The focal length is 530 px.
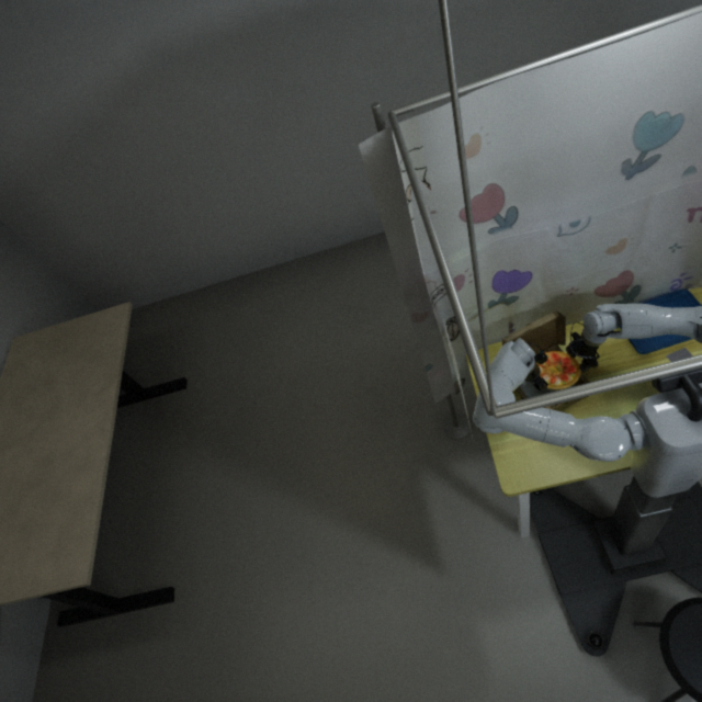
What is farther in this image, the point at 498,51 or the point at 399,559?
the point at 498,51

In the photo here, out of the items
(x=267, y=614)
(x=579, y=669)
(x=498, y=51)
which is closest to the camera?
(x=579, y=669)

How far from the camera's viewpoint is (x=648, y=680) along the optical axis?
80.18 inches

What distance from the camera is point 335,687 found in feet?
7.57

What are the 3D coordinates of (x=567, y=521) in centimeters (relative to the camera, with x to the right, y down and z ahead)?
(96.1, 75.7, 237.2)

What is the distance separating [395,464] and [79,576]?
1.51 metres

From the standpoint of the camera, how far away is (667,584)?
219.1cm

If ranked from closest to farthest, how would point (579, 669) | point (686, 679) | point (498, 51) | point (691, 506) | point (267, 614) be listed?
point (686, 679) < point (579, 669) < point (691, 506) < point (267, 614) < point (498, 51)

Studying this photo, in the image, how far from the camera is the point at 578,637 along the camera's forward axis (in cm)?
213.8

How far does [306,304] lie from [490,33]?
6.199 feet

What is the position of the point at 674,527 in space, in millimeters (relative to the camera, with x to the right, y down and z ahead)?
(1357, 739, 2245)

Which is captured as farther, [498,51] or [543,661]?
[498,51]

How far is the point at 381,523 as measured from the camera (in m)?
2.65

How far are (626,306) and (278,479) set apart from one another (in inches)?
77.82

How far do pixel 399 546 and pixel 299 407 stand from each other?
3.307 feet

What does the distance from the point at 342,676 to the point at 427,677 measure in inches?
14.49

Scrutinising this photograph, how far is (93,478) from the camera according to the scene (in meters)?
2.36

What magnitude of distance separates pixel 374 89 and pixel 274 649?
115.01 inches

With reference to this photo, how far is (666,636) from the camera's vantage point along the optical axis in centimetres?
173.0

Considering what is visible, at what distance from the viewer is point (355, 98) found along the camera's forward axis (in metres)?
3.01

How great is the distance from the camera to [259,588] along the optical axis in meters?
2.63

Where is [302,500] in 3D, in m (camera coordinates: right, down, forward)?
(-0.258, 0.793, 2.830)

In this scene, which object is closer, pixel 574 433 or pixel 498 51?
pixel 574 433
